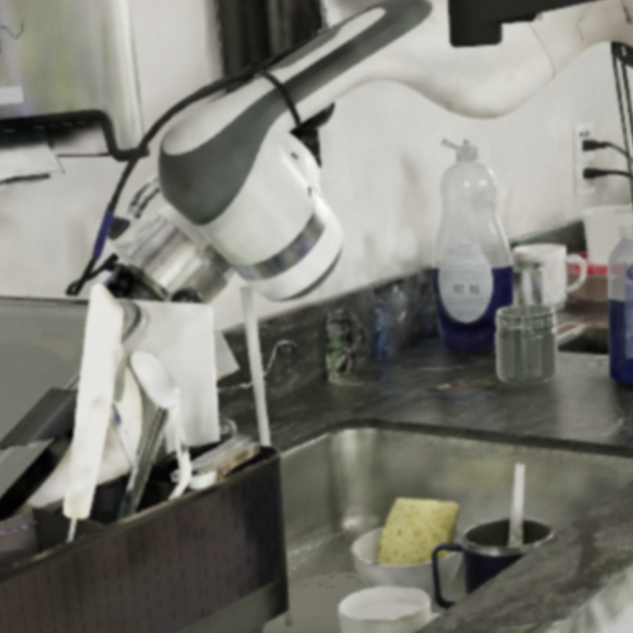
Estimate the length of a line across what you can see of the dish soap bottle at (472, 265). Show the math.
Physical span ≈ 24.4 cm
Edges: (472, 161), (472, 351)
Span in the image = 351 - 161 = 190 px
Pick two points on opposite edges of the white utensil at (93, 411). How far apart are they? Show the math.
Physical span ≈ 12.9 cm
Edges: (80, 519), (108, 291)
Span in the image = √((108 - 80)² + (519 - 291)²) = 230 px
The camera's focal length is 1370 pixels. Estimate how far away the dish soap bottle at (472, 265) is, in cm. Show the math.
Distance = focal length · physical span / span in the image = 1370 · 24.4 / 190 = 175.9 cm
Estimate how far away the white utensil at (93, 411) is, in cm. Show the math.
Distance = focal length · physical span / span in the image = 1370 · 12.9 / 230 = 76.8 cm
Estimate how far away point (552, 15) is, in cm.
110.1
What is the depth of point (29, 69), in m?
1.038
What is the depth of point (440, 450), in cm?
151.5
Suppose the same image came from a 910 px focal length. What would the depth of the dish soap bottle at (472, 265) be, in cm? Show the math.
Distance = focal length · physical span / span in the image = 910 · 24.4 / 190 = 116.9 cm
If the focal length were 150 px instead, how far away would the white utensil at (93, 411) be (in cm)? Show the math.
Distance = focal length · physical span / span in the image = 150 · 12.9 / 230 = 8.4 cm
